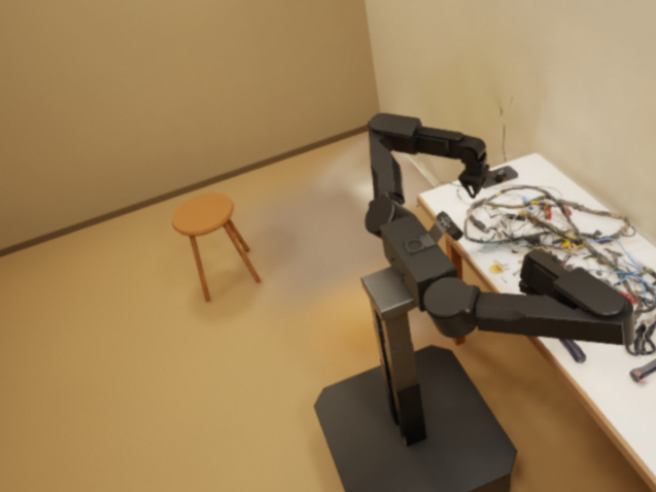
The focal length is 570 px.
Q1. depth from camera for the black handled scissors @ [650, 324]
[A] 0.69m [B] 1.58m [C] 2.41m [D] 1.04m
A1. [B]

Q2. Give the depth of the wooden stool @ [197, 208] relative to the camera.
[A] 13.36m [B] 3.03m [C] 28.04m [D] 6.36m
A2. [B]

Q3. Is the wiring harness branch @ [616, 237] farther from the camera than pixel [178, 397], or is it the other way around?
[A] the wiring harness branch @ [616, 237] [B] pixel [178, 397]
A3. [B]

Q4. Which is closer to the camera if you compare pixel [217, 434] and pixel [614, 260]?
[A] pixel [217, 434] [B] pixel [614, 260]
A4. [B]

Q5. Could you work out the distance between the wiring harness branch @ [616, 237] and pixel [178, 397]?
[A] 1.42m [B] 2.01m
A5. [B]

